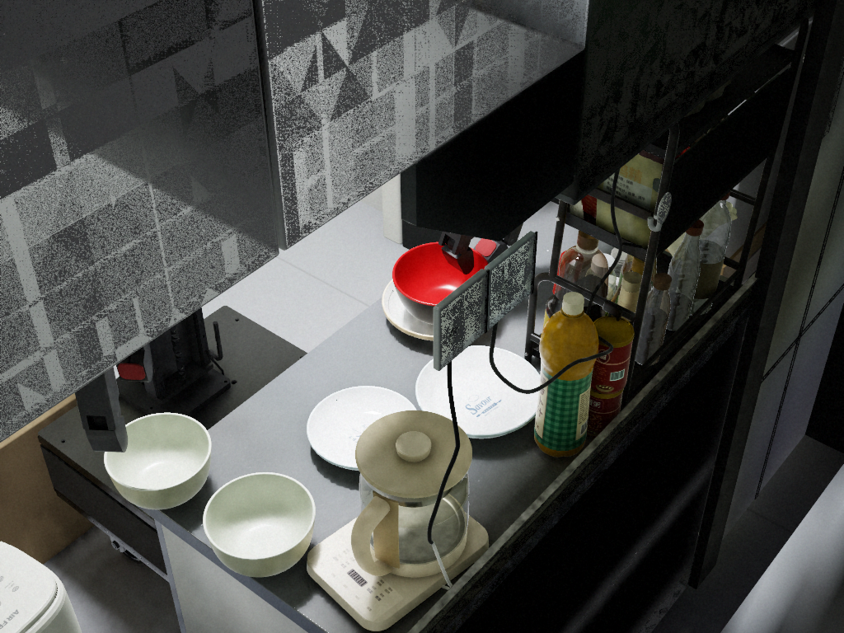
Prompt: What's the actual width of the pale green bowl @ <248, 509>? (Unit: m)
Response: The width of the pale green bowl @ <248, 509> is 0.15 metres.

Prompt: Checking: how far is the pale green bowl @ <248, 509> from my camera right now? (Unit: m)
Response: From the viewpoint of this photo, the pale green bowl @ <248, 509> is 1.64 metres away.

